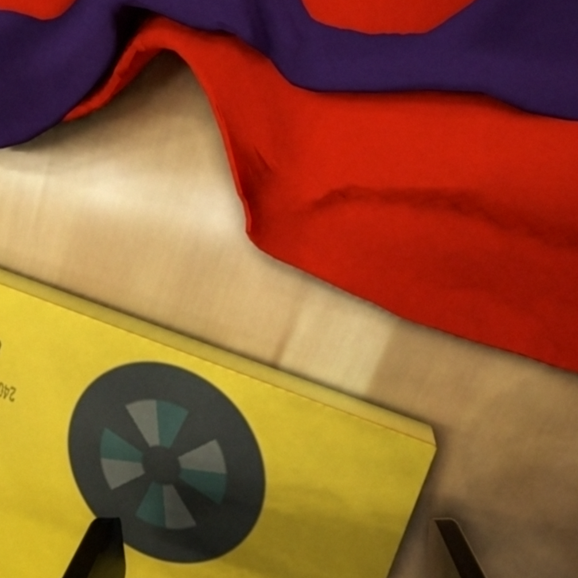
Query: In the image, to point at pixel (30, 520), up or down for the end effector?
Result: I'd say down.
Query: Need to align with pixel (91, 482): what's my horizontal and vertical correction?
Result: 2.3in to the left and 0.2in up.
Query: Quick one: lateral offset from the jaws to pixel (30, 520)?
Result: Something like 3.3in to the left.
